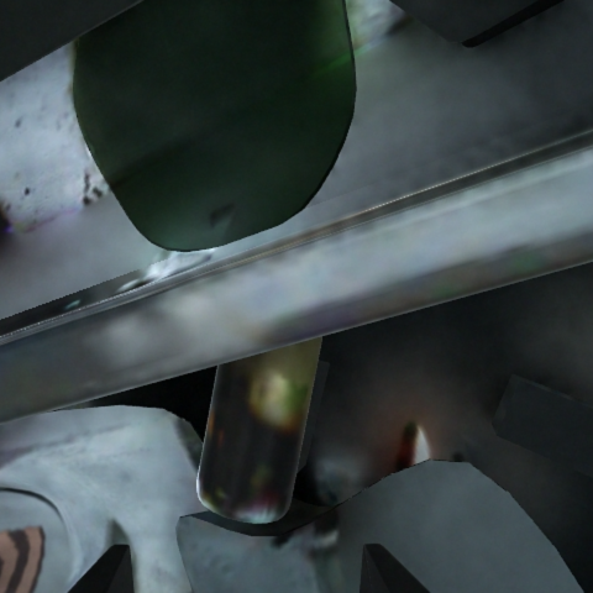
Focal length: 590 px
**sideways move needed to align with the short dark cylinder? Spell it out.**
Five millimetres right.

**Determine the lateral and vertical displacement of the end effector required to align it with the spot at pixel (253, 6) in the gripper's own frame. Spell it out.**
Four millimetres right and one hundred seven millimetres up.

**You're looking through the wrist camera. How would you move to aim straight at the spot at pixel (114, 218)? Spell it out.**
Forty-eight millimetres left and thirty-four millimetres up.

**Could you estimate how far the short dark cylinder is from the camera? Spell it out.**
One hundred thirty millimetres.

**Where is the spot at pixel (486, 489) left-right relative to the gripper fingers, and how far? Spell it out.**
Fifty-three millimetres right.

